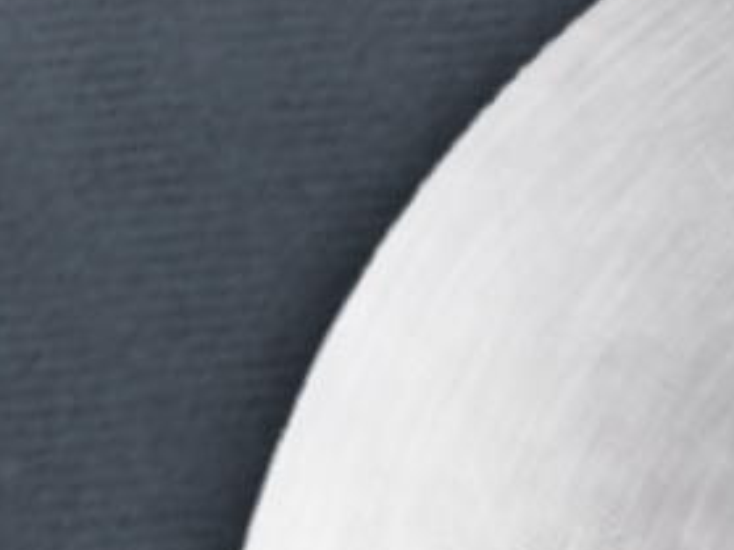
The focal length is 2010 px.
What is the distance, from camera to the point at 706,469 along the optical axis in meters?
0.123

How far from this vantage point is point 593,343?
124 mm

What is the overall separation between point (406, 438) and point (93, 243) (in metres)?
0.026

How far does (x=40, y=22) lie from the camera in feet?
0.443

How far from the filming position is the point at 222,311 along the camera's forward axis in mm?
132

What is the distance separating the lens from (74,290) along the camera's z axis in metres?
0.132

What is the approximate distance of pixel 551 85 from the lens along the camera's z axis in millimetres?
126

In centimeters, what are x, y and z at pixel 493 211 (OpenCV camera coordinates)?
(0.8, -0.4, 12.5)

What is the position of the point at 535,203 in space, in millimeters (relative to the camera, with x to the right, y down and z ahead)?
(10, -4, 125)

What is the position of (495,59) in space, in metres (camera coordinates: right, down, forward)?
(0.009, -0.014, 0.135)

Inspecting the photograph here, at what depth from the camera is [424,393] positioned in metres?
0.123

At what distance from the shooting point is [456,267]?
0.408 ft

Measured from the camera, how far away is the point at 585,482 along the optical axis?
123 millimetres
